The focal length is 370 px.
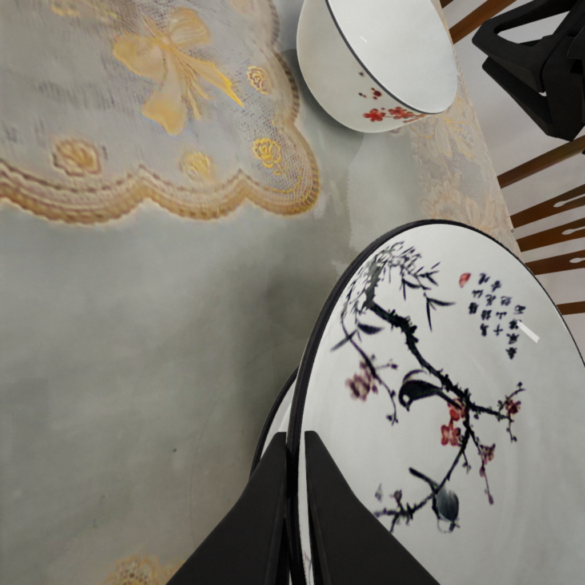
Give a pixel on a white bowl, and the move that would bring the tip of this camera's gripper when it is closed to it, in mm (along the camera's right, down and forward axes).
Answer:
(414,61), offset (99, -233, 198)

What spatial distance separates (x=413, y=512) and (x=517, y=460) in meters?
0.076

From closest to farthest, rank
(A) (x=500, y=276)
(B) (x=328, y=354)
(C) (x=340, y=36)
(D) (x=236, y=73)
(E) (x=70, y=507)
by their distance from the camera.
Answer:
1. (B) (x=328, y=354)
2. (E) (x=70, y=507)
3. (A) (x=500, y=276)
4. (C) (x=340, y=36)
5. (D) (x=236, y=73)

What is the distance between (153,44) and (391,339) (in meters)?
0.216

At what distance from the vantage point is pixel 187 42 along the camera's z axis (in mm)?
230

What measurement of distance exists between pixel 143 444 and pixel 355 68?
9.23 inches

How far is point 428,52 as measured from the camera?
0.960 feet

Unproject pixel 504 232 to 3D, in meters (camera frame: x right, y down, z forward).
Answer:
(0.235, -0.066, 0.408)

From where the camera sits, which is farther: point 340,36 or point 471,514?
point 340,36

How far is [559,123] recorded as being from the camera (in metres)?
0.236

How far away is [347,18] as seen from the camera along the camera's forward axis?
29.4cm

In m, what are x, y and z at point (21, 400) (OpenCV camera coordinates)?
(-0.108, 0.043, 0.147)

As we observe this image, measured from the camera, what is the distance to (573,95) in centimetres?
20.6

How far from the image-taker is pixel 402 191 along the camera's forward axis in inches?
12.60

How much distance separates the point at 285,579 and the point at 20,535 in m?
0.120

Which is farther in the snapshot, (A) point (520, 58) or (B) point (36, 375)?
(A) point (520, 58)

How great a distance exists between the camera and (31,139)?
0.556ft

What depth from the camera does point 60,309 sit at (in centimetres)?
16.1
